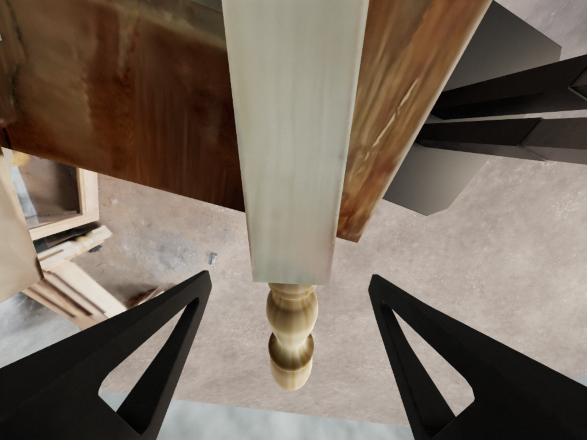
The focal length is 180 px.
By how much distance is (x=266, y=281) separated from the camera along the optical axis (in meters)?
0.151

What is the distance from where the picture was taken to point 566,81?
0.292 meters

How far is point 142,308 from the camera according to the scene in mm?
66

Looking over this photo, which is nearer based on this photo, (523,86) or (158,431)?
(158,431)

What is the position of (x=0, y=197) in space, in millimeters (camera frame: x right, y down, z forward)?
(-271, -21, 162)

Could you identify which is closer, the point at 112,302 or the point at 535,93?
the point at 535,93

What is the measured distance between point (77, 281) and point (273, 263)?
64.71 inches

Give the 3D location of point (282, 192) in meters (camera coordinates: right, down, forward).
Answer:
(-0.007, -0.018, 0.116)

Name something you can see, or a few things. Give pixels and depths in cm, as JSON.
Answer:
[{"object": "pale furniture leg", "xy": [278, 93], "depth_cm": 9.3}]

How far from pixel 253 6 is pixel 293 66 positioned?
2.8 cm

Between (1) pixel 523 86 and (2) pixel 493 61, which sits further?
(2) pixel 493 61

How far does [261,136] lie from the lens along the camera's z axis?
0.335 feet

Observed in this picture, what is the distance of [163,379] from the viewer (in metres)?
0.075

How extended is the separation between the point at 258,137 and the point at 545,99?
0.577 m

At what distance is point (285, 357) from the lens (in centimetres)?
22.0

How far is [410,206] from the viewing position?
0.762 meters

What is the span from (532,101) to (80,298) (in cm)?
210.8

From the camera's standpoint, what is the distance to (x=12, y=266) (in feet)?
0.608
